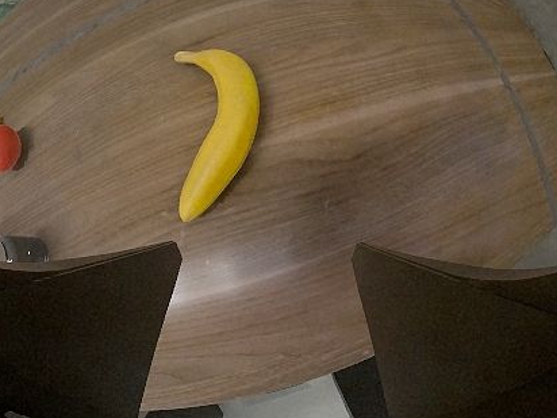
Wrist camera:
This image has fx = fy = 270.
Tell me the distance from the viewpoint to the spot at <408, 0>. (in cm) 25.2 cm.
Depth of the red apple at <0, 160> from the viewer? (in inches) 7.1 in.
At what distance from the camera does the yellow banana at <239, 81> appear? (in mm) 197 mm.
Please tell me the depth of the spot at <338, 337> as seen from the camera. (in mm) 215 mm.
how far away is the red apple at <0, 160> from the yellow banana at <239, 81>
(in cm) 28.7 cm.
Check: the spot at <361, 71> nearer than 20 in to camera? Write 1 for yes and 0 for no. 1
